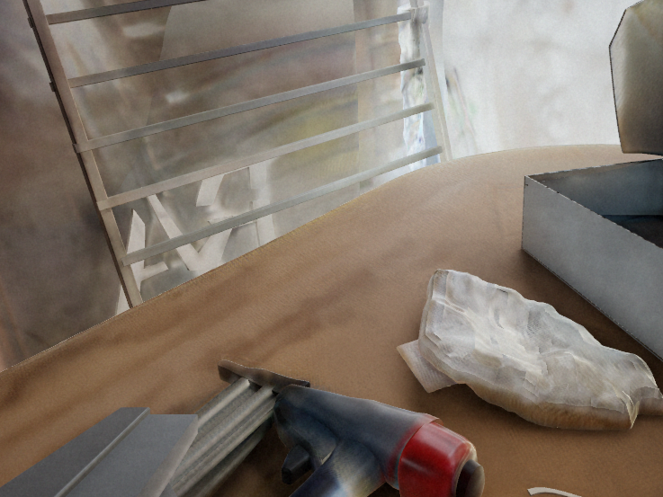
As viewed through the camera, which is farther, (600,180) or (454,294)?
(600,180)

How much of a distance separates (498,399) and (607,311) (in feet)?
0.582

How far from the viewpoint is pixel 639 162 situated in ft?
2.404

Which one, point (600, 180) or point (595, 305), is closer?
point (595, 305)

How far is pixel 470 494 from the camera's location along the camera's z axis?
0.391 meters

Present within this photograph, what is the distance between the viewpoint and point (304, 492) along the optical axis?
1.304ft

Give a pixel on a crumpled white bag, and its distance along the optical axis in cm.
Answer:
(550, 357), 51.8 cm

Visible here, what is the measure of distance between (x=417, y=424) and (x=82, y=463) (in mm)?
370

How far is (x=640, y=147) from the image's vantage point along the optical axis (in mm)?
732

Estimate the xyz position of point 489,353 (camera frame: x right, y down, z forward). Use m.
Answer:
(0.127, 0.084, 0.503)

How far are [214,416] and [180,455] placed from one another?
40.8 cm

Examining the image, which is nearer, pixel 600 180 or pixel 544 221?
pixel 544 221

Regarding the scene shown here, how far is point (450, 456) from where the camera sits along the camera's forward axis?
396 millimetres

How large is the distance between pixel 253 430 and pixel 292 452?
0.040 m

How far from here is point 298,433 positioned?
44.6 cm

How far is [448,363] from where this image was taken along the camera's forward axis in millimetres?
491

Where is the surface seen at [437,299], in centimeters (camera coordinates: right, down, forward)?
(9.5, 4.6, 56.5)

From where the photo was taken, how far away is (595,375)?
1.633 ft
